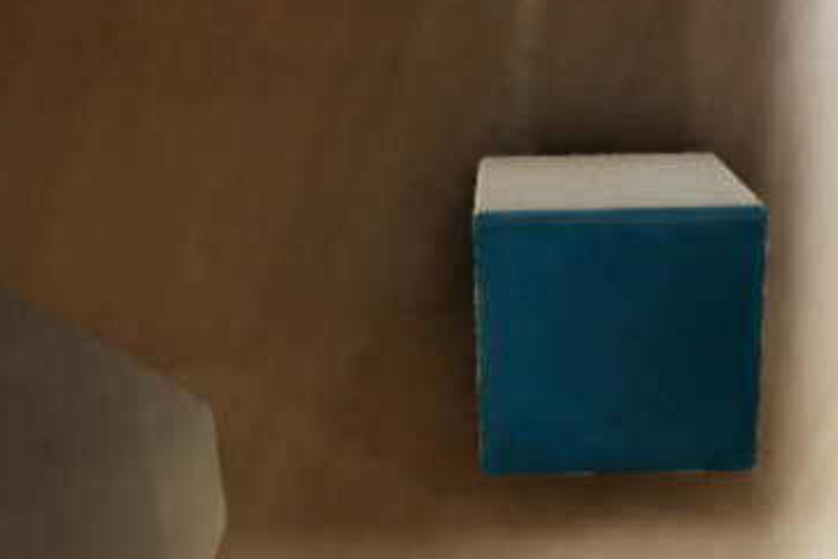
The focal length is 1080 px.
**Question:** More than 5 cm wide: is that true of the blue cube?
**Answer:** No

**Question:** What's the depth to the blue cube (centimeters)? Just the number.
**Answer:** 10.9

